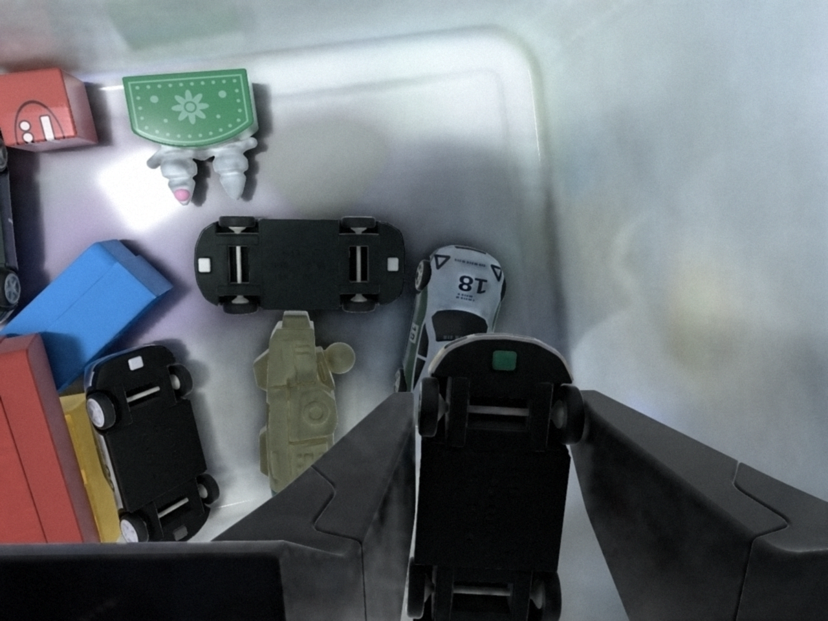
For the TCP to aim directly at the upturned toy car at x=132, y=455, the required in-plane correction is 9.1 cm left and 3.7 cm down.
From the hand's current position, the green toy at x=201, y=123 is to the left.
The along-axis distance from the fingertips to the green toy at x=201, y=123 works out to 7.0 cm.
Of the khaki toy at x=290, y=416 and the blue block at x=79, y=318, the one the claw is nearest to is the khaki toy.
For a straight-on approach to the small red block at x=58, y=113, shift the end effector 10.4 cm left and 5.2 cm up.
In the pointing direction, the distance still to close between the jaws and the upturned toy car at x=132, y=455 is 4.4 cm.
The approach depth from the fingertips to the small red block at x=58, y=113 is about 6.4 cm.
